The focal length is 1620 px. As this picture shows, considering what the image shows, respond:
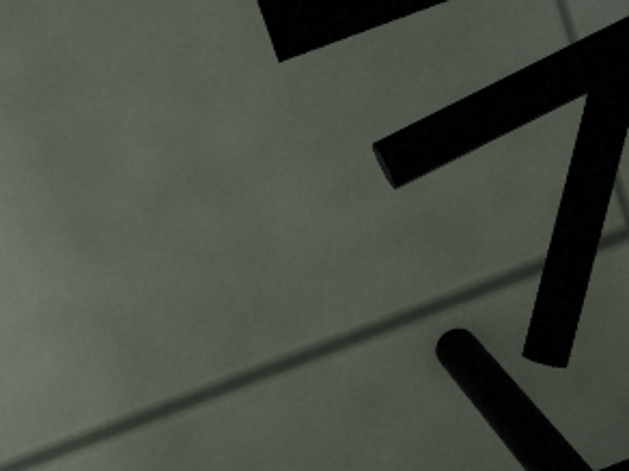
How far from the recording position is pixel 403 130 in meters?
0.850

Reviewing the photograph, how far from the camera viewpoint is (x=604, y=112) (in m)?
0.830

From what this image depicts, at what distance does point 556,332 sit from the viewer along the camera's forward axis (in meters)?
0.847

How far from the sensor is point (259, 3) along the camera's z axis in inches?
33.06

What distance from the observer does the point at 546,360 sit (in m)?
0.850

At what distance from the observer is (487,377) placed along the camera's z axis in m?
0.826
